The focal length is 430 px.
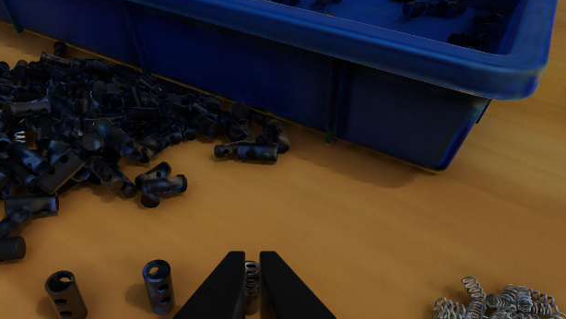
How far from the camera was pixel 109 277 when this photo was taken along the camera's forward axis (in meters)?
0.15

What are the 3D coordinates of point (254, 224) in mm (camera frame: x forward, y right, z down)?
(169, -11, 26)

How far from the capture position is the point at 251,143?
195mm

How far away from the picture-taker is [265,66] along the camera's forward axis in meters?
0.20

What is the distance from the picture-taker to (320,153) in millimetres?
206

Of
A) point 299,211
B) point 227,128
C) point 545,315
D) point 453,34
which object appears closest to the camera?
point 545,315

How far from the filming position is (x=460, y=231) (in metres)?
0.17

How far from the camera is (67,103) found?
0.21m

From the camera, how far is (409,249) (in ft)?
0.54

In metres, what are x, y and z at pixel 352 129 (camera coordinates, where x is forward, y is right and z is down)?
(0.203, 0.031, -0.014)

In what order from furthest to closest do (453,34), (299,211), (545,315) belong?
(453,34)
(299,211)
(545,315)

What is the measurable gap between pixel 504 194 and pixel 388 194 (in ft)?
0.16

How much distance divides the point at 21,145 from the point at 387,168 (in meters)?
0.16

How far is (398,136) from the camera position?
0.634 ft

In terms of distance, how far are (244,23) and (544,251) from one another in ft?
0.47

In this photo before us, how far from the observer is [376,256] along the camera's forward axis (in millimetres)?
161

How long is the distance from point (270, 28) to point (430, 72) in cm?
6.3

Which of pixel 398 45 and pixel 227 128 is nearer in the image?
pixel 398 45

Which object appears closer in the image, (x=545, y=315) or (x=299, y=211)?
(x=545, y=315)

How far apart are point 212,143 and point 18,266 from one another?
0.318 ft

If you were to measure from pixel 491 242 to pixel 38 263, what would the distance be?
0.549 feet

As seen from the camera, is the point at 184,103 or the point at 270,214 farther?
the point at 184,103

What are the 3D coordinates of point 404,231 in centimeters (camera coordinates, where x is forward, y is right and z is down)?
(17.1, 4.6, 2.8)
